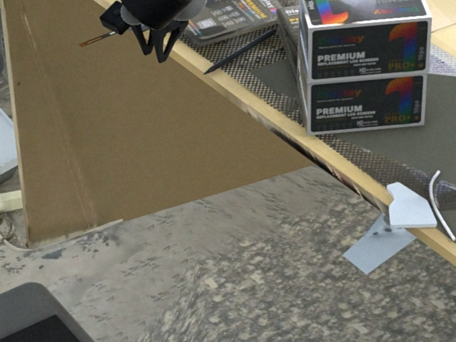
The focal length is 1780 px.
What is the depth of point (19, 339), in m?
3.243
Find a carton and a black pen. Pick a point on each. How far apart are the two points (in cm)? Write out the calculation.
Carton: pixel (374, 33), depth ≈ 269.0 cm
Black pen: pixel (237, 52), depth ≈ 295.2 cm
Difference across the image ≈ 22.4 cm
Depth difference = 295.2 − 269.0 = 26.2 cm
Total distance = √(difference across the image² + depth difference²) = √(22.4² + 26.2²) = 34.5 cm
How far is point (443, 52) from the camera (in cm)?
298.4
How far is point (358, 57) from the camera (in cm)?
270.9
